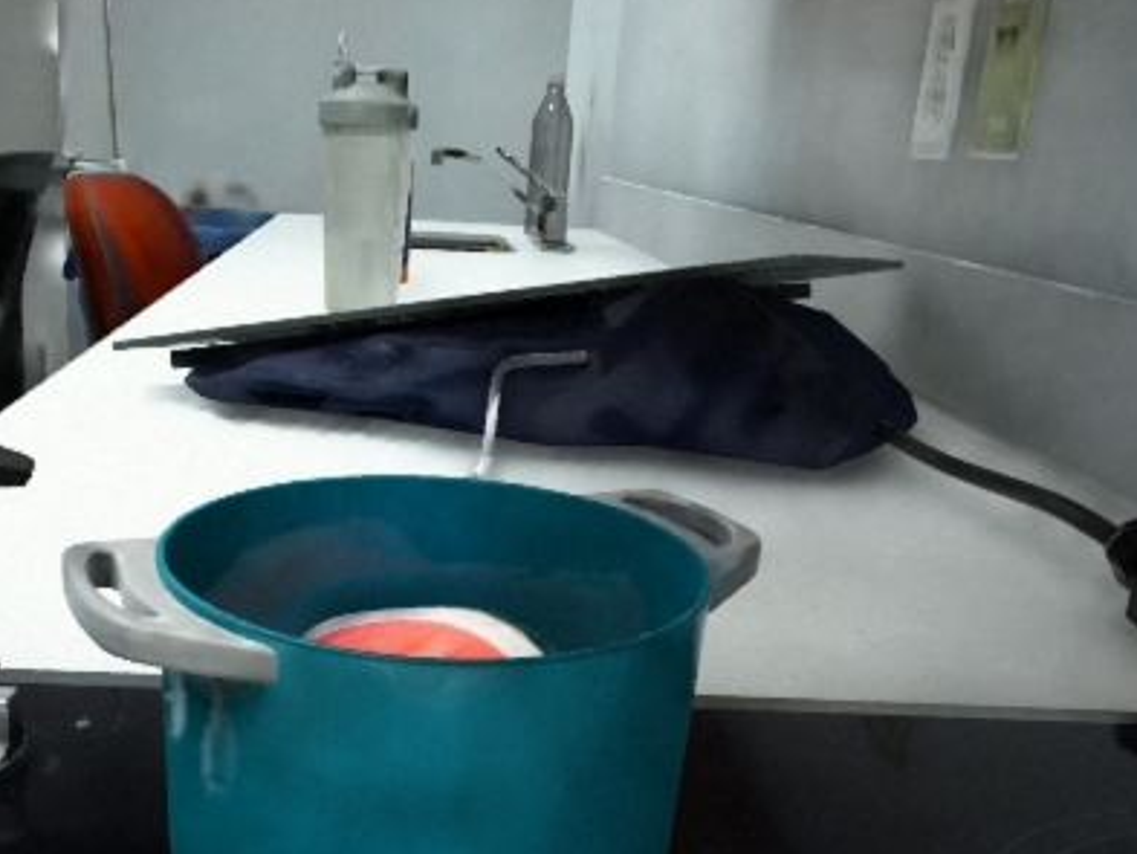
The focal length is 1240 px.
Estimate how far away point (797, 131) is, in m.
1.267
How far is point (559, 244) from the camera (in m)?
1.921
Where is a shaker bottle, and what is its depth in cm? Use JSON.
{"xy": [365, 230], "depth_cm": 112.1}
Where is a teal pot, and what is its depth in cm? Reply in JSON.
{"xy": [446, 771], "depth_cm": 21.1}
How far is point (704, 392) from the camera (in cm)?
65.0
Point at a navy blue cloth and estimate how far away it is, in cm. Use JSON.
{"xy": [623, 366], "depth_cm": 66.2}
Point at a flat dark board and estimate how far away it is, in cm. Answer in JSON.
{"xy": [481, 302], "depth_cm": 70.3}
